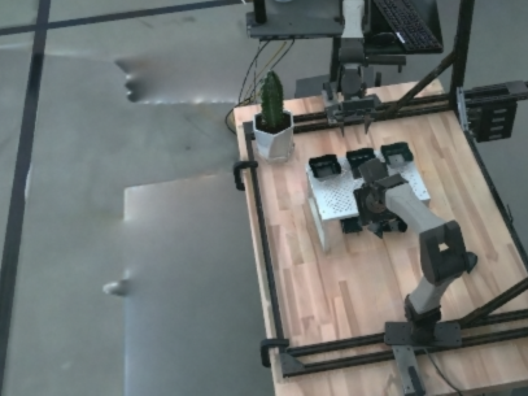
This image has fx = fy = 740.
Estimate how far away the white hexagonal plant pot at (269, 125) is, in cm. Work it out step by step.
Physical span: about 11.9 cm
Opposite edges: (255, 114), (291, 114)
Apparent span = 291 - 255 = 36 px
Depth = focal length * physical span / apparent span = 740 * 11.9 / 36 = 244.6 cm
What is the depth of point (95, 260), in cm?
329.9
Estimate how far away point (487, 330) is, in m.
1.986
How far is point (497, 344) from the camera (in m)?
1.955
